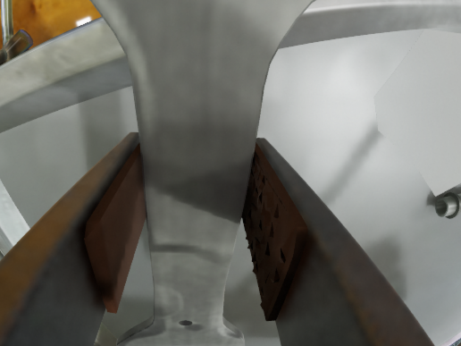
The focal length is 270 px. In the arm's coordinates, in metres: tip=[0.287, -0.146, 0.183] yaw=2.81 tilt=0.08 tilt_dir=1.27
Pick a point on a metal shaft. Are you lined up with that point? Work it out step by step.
Metal shaft: at (450, 207)
Going straight down, the gripper lands at: (197, 101)
Error right in the picture ≈ 0.272 m
Error up in the picture ≈ -0.082 m
Picture right, in the arm's axes = (cos(yaw), sin(yaw)) = (cos(2.81), sin(2.81)) = (-0.946, 0.326)
Picture up, in the arm's axes = (-sin(yaw), cos(yaw)) = (-0.326, -0.946)
Move = error right * picture right + error up * picture up = 0.272 * (-0.946, 0.326) + (-0.082) * (-0.326, -0.946) = (-0.231, 0.166) m
Target = tip + move = (0.287, -0.146) + (-0.231, 0.166) = (0.056, 0.020) m
Length of the move = sqrt((-0.231)^2 + 0.166^2) = 0.284 m
Lined up (within 0.02 m)? 0.284 >= 0.02, so no
